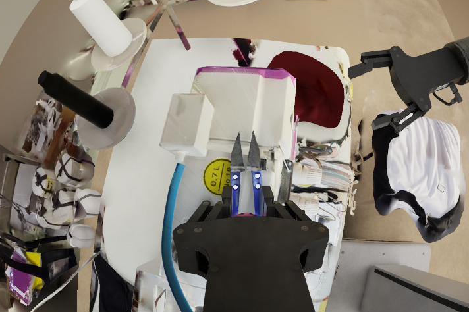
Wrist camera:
I need to point straight at the black thread cone at pixel (86, 110). How much left/right, how much up/down? (in mm)
226mm left, 61mm up

tcp to the black thread cone at pixel (86, 110) along the approach axis, how far
(in mm)
127mm

